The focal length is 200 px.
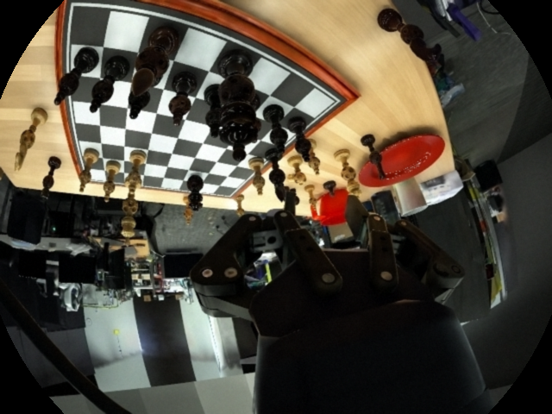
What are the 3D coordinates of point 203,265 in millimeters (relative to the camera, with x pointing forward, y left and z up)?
(81, 31, -25)

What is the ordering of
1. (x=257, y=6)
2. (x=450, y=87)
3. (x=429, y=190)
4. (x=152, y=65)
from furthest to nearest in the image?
(x=450, y=87)
(x=429, y=190)
(x=257, y=6)
(x=152, y=65)

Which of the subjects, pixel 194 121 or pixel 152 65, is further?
pixel 194 121

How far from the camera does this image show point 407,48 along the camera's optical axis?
6.60 inches

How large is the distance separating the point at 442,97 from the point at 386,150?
4.715ft

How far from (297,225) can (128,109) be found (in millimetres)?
239

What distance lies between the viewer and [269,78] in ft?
0.638

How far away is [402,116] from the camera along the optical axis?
11.83 inches

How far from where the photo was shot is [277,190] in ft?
1.006

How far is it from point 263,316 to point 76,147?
35.0 cm

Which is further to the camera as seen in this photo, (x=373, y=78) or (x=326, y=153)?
(x=326, y=153)

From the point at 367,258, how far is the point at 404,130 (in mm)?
384

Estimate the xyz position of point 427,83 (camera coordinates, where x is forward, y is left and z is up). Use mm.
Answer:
(220, -243, 198)

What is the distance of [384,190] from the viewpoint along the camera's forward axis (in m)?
0.670

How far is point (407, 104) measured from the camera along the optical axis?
0.272m

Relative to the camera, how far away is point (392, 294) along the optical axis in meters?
0.069

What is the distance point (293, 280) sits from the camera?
3.10 inches
